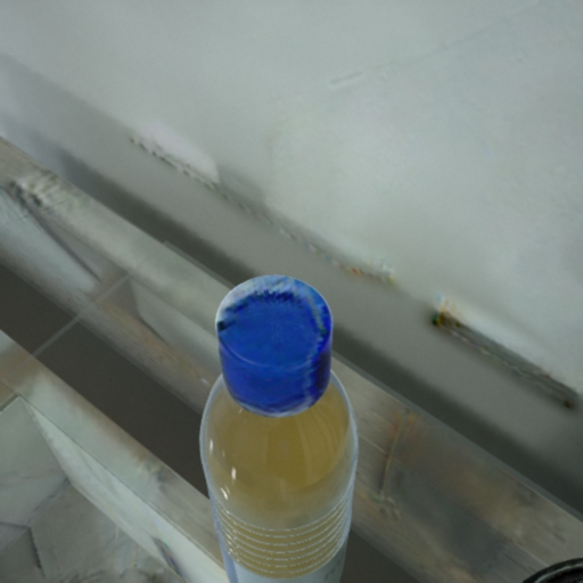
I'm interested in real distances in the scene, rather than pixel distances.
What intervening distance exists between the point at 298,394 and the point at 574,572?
13.0cm

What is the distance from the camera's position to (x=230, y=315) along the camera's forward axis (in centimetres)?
18.6

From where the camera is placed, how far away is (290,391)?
187 mm

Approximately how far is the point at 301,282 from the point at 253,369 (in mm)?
28

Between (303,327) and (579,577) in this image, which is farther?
(579,577)

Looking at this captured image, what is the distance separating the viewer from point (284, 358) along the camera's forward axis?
0.179 metres

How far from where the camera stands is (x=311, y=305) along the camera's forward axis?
18.8 centimetres

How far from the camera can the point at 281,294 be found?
0.191m

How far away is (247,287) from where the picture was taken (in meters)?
0.192

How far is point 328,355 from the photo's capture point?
7.48 inches

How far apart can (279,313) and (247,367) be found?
0.056 feet

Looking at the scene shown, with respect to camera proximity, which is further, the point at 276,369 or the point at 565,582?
the point at 565,582

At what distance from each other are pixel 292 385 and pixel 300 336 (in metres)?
0.013

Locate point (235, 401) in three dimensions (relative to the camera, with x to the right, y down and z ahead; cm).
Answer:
(-1.5, 3.0, 19.9)

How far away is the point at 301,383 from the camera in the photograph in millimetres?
186

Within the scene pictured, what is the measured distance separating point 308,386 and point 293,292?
0.025m

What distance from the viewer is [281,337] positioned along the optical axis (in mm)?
182

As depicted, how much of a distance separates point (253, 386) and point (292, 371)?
0.012 m

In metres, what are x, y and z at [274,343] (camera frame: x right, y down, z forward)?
(-0.004, 0.013, 0.181)

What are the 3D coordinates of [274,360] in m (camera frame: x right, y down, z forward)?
(-0.004, 0.017, 0.178)

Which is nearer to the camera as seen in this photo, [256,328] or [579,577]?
[256,328]
